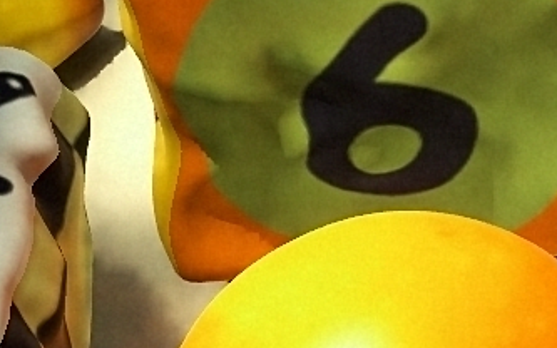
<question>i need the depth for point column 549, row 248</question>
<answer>65.8 centimeters</answer>
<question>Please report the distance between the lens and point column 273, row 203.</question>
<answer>65.7 centimeters</answer>
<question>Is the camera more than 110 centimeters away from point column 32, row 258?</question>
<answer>no</answer>
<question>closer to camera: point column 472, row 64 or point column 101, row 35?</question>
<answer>point column 472, row 64</answer>
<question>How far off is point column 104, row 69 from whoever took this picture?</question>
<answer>72.1 centimeters</answer>
